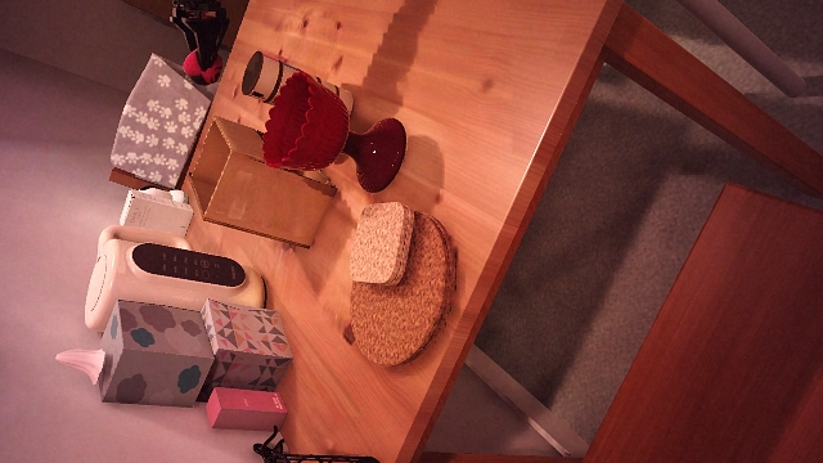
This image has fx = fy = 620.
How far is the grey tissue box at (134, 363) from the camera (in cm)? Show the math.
True size ≈ 14.5 cm
Edges: (132, 403), (139, 302)
Size in pixels = sqrt((139 - 132)^2 + (403 - 302)^2) = 101 px
Distance = focal length * true size / size in pixels = 620 * 14.5 / 101 = 89.0 cm
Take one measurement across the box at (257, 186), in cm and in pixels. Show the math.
True size ≈ 23.0 cm
Edges: (196, 160), (325, 216)
Size in pixels = sqrt((325 - 196)^2 + (216 - 160)^2) = 141 px
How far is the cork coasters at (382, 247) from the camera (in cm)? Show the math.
True size ≈ 10.1 cm
Edges: (375, 284), (391, 202)
Size in pixels = sqrt((391 - 375)^2 + (284 - 202)^2) = 84 px
Distance = focal length * true size / size in pixels = 620 * 10.1 / 84 = 74.5 cm
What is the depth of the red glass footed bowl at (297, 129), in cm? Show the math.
True size ≈ 19.5 cm
Edges: (268, 109), (397, 174)
Size in pixels = sqrt((397 - 268)^2 + (174 - 109)^2) = 144 px
Distance = focal length * true size / size in pixels = 620 * 19.5 / 144 = 84.0 cm
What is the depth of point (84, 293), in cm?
108.4
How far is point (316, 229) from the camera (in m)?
0.976
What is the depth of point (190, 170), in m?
1.632
